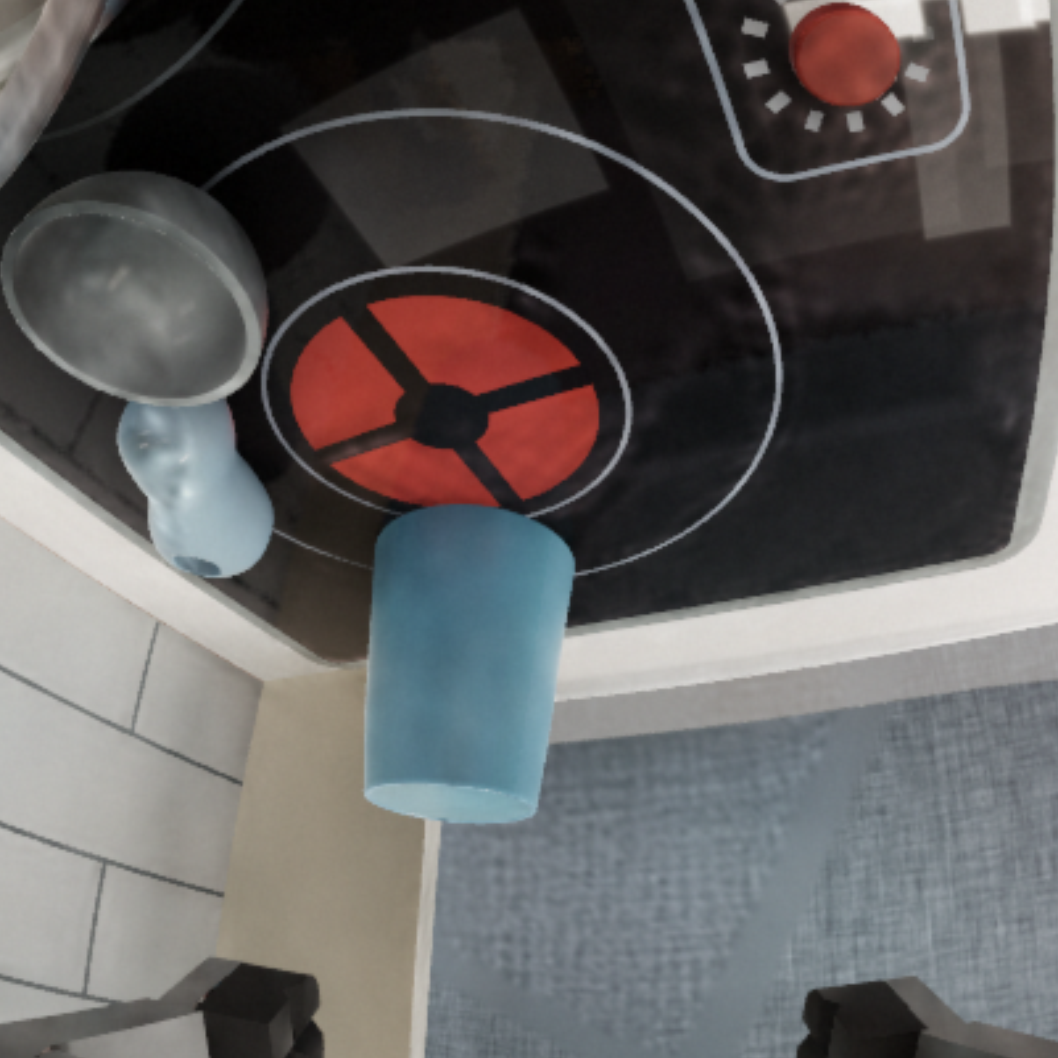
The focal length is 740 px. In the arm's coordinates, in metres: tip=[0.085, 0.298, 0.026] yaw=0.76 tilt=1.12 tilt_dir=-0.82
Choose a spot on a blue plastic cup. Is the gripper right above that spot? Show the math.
Blue plastic cup: at (457, 592)
Where the gripper would land: (579, 475)
Gap right in the image ≈ -0.021 m
Gap up in the image ≈ -0.010 m
Image right, in the arm's axes = (cos(yaw), sin(yaw)) = (cos(0.76), sin(0.76)) = (0.725, 0.689)
Image up, in the arm's axes = (-sin(yaw), cos(yaw)) = (-0.689, 0.725)
Move = gap right × image right + gap up × image up = -0.021 × (0.725, 0.689) + (-0.010) × (-0.689, 0.725) = (-0.008, -0.022) m
Target = tip + move = (0.085, 0.298) + (-0.008, -0.022) = (0.077, 0.276) m
Length of the move = √((-0.008)² + (-0.022)²) = 0.023 m
Lined up (within 0.02 m)? 0.023 ≥ 0.02, so no
